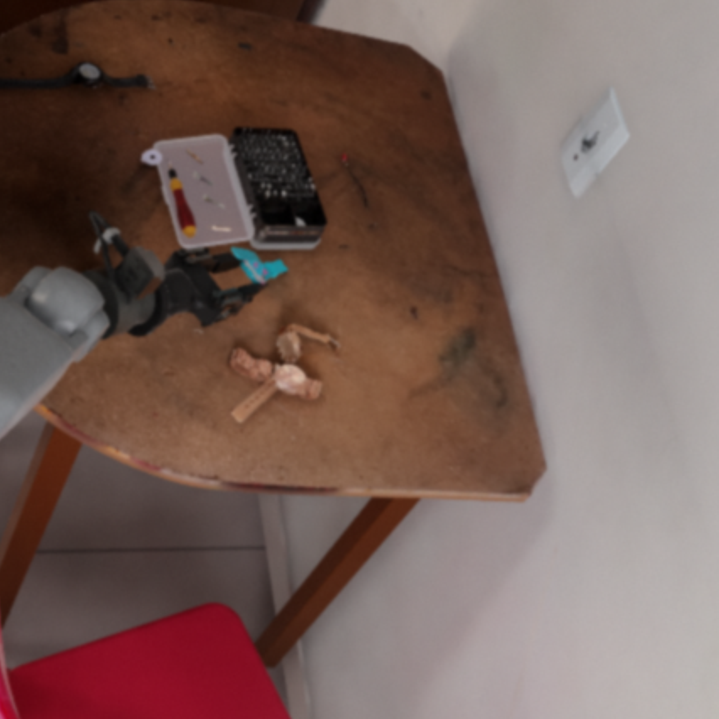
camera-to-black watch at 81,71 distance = 1.77 m.
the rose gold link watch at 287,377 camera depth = 1.62 m.
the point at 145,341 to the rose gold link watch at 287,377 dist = 0.17 m.
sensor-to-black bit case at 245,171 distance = 1.74 m.
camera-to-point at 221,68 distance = 1.90 m.
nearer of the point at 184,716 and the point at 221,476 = The point at 221,476.
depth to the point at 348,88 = 1.97 m.
